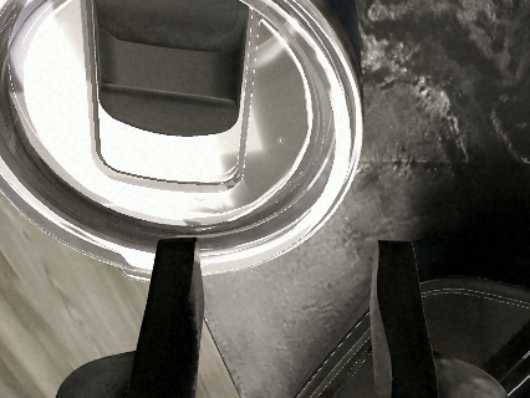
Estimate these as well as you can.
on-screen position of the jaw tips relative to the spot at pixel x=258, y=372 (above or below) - Above
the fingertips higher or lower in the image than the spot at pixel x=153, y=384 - Higher
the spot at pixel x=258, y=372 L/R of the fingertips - Left
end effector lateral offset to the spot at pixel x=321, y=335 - 1.5 centimeters to the right
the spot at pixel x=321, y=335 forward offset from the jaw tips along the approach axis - 13.0 centimeters
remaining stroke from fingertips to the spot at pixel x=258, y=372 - 13.1 centimeters
